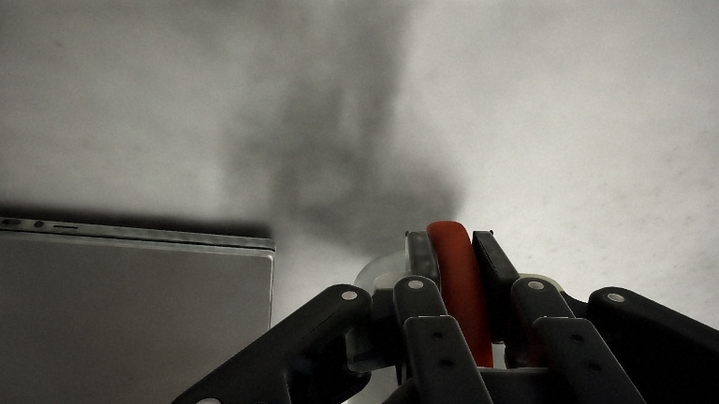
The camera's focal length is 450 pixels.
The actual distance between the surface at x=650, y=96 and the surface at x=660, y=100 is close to 6 mm.
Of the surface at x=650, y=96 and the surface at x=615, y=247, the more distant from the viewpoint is the surface at x=615, y=247.
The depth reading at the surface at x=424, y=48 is 192 mm.
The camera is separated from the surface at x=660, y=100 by 216 mm.
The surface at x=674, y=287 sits 329 mm from the camera.
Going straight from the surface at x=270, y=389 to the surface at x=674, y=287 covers 345 mm.
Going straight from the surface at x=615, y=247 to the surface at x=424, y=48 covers 195 mm.
